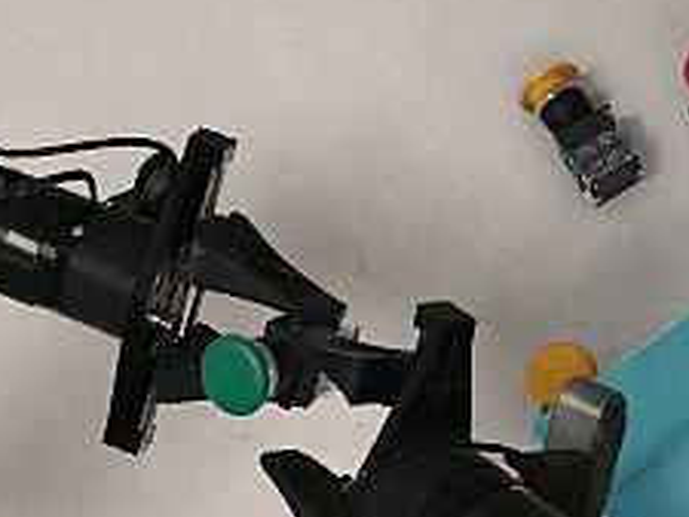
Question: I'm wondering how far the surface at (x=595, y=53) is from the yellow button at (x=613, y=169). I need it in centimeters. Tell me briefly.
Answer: Just about 10 centimetres.

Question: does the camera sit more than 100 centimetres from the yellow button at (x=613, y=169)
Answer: yes

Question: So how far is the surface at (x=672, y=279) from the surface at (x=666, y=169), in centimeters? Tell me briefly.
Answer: Looks like 7 centimetres.

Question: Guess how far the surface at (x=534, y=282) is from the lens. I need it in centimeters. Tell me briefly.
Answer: Close to 214 centimetres.

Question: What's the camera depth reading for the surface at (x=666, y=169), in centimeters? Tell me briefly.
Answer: Close to 216 centimetres.

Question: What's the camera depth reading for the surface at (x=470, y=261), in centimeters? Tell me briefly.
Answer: 216 centimetres or so.

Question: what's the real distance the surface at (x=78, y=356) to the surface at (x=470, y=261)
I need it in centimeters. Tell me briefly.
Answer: Close to 22 centimetres.

